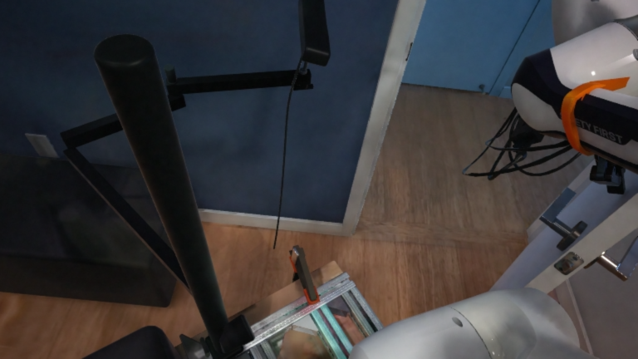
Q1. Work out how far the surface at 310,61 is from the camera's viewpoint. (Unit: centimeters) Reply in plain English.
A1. Estimated at 63.4 centimeters.

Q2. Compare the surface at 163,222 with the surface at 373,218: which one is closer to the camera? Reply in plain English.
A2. The surface at 163,222, by the look of it.

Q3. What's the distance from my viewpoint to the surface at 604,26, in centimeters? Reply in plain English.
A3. That's 43.2 centimeters.

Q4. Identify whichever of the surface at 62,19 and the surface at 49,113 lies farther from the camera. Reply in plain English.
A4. The surface at 49,113 is farther.

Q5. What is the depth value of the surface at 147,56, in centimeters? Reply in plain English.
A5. Approximately 24.4 centimeters.

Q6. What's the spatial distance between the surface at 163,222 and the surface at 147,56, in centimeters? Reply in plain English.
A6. roughly 18.2 centimeters

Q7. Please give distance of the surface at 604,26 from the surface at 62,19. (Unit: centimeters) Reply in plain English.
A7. roughly 117.5 centimeters

